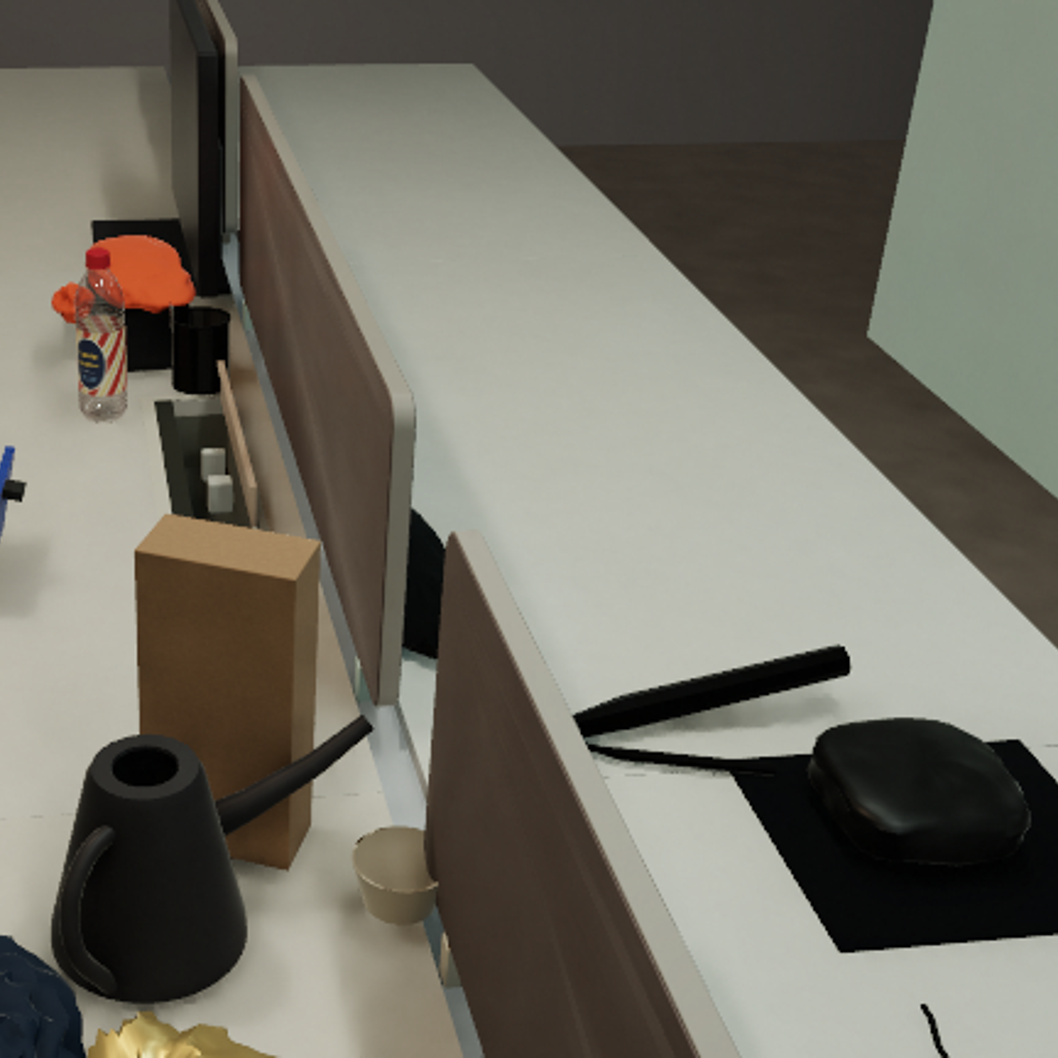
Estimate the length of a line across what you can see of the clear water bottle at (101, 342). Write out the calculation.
Real span: about 20.2 cm
Edge pixels: (101, 269), (101, 420)
Apparent span = 420 - 269 = 151 px
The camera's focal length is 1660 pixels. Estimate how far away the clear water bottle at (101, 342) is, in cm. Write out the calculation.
Depth = focal length * real span / apparent span = 1660 * 20.2 / 151 = 222.1 cm
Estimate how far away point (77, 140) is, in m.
3.398
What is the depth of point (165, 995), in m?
1.270
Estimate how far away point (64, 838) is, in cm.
144.9
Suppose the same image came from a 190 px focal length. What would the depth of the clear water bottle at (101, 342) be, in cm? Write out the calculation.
Depth = focal length * real span / apparent span = 190 * 20.2 / 151 = 25.4 cm
